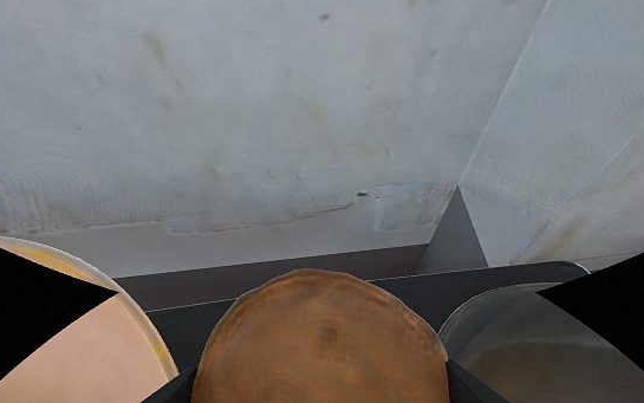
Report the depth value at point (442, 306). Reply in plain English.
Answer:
Somewhere near 301 mm.
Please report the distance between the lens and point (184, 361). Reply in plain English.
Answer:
Its depth is about 281 mm.
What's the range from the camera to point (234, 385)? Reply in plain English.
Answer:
Roughly 111 mm.
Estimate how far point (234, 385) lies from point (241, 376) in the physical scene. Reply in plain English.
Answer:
Around 3 mm.
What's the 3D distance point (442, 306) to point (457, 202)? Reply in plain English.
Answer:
Estimated: 349 mm.
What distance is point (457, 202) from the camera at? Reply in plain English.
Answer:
I'd say 617 mm.
